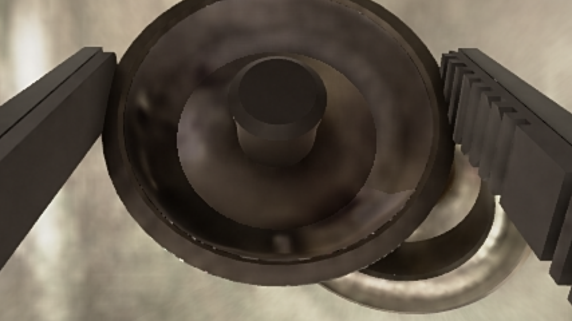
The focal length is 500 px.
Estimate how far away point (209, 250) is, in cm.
7.9
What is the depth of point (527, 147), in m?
0.061
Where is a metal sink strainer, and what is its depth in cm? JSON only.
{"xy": [233, 74], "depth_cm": 10.8}
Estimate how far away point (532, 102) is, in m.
0.071
